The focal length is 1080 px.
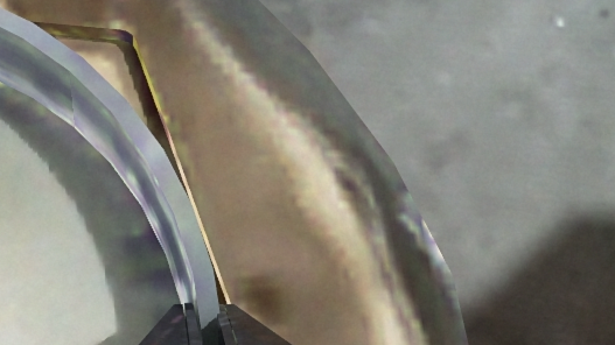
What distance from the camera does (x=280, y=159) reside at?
0.174 metres

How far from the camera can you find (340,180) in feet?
0.580

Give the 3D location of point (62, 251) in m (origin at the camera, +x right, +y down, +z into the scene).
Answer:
(-0.034, 0.011, 0.145)

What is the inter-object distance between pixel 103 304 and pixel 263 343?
3.9 centimetres

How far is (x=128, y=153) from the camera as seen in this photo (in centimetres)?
13.8

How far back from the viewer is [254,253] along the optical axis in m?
0.168

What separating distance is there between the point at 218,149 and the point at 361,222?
0.025m

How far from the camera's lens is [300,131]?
0.178 metres

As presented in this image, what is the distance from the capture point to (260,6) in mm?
189

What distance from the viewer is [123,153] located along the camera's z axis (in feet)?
0.460

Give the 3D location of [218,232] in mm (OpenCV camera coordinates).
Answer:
(-14, 9, 168)

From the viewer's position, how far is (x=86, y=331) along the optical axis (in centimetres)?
14.2

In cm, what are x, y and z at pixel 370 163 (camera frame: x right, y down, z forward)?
(1.0, -0.1, 18.0)

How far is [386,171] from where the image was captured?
18.1 cm
